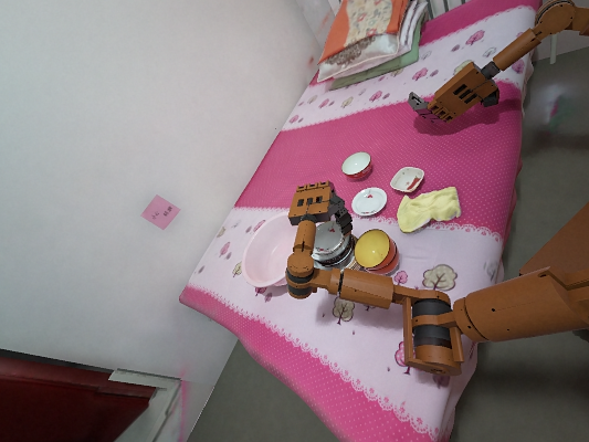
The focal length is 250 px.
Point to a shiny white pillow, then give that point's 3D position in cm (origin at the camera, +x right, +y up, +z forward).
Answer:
[382, 41], at (46.0, 93.6, 131.1)

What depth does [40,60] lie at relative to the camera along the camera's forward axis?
0.975m

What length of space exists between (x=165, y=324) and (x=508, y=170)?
66.70 inches

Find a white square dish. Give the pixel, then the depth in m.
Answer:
(401, 179), 0.963 m

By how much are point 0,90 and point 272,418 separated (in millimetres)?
1849

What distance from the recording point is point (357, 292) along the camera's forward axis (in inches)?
21.35

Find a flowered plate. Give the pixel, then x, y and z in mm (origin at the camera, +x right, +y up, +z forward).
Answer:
(361, 202), at (274, 73, 1023)

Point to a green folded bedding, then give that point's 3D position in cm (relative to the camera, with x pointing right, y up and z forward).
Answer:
[384, 67], at (52.1, 89.2, 146.5)

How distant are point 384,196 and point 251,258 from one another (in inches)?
23.99

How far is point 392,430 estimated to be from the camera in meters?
0.581

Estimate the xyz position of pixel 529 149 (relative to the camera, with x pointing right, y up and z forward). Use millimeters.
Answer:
(1204, 363, 1293)

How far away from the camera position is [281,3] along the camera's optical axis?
1763 millimetres

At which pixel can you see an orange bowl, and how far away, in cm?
(370, 252), 84.4 cm

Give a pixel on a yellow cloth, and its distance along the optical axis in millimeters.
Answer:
(440, 207), 814 millimeters

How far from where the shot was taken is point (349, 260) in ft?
2.887

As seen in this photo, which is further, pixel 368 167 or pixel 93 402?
pixel 93 402

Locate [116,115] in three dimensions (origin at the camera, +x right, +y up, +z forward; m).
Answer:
(-0.834, 0.493, 1.159)

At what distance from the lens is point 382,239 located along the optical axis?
2.680 feet

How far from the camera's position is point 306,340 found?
0.823 meters

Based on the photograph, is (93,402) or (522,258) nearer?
(522,258)

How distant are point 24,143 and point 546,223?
2163 mm

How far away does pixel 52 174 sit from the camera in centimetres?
102.5

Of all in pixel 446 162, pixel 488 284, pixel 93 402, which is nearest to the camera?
pixel 488 284
